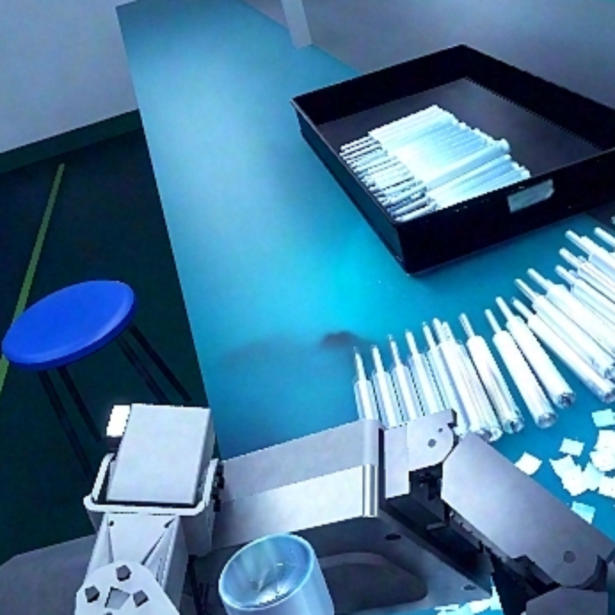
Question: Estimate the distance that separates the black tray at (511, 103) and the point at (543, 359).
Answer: 596 millimeters

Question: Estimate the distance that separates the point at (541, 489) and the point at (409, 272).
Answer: 527 millimeters

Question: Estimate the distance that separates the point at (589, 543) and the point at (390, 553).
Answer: 76 millimeters

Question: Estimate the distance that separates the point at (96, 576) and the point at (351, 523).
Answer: 70 millimeters

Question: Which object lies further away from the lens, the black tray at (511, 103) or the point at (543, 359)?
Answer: the black tray at (511, 103)

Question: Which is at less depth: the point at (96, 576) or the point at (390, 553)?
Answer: the point at (96, 576)

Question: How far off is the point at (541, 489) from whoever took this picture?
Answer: 163 millimeters

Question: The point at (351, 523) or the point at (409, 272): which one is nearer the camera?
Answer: the point at (351, 523)

